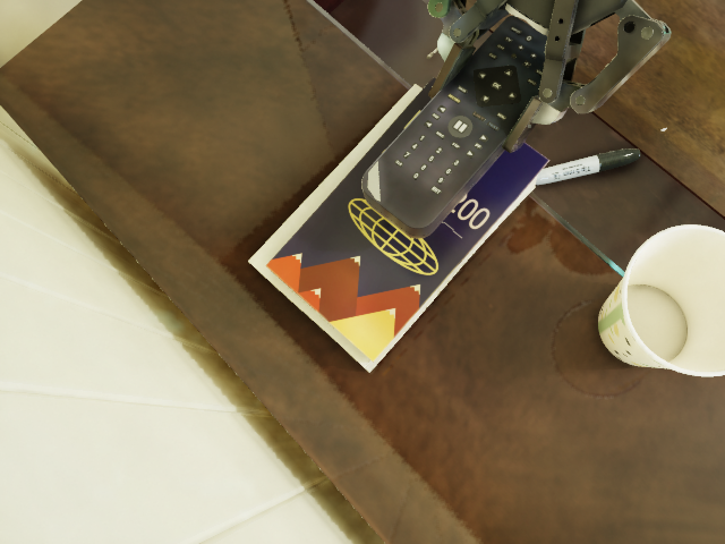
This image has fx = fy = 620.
Estimate the distance from the camera to the white marker at <563, 172>. In centimetres, please. Return JSON. -> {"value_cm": 75.2}
From this vantage point, how far off is the surface at <36, 348>? In centimetres, please. Return JSON. -> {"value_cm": 27.9}
Estimate how far from the lens the black remote control at <472, 142> is. In centimetres, please. Return JSON. -> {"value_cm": 39.2}
What's the depth to the surface at <278, 171>? In centimetres, please. Return JSON. -> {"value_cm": 52.7}
